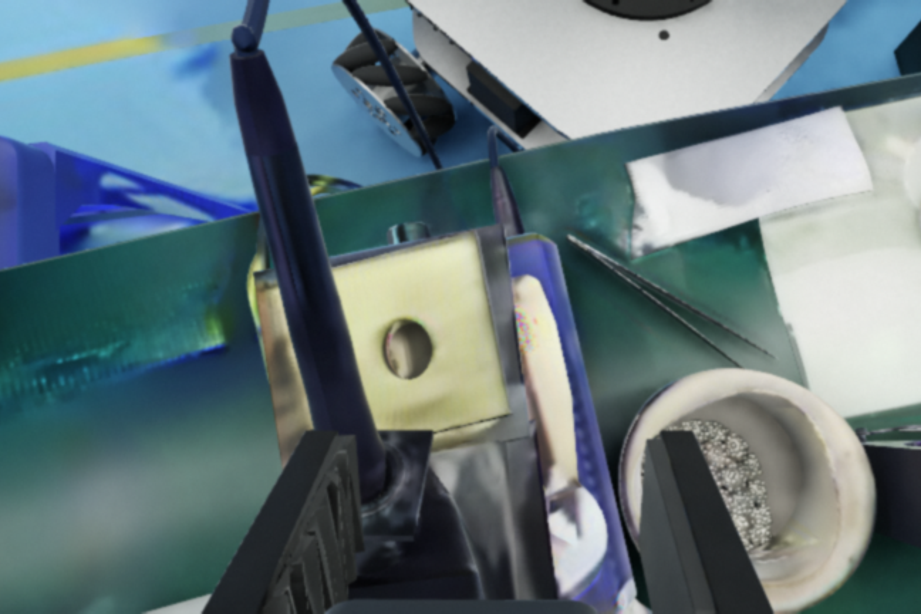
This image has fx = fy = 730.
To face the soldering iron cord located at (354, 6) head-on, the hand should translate 0.053 meters to the left and 0.092 meters up.
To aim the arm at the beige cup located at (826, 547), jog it 0.130 meters to the right and 0.116 meters down.
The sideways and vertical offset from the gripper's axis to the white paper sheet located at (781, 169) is 0.137 meters to the right and 0.013 meters up.
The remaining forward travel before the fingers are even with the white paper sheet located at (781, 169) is 0.250 meters.
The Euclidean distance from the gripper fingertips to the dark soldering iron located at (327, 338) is 0.059 meters.
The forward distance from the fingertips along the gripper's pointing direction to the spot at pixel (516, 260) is 0.147 meters.
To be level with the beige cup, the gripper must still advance 0.117 meters.
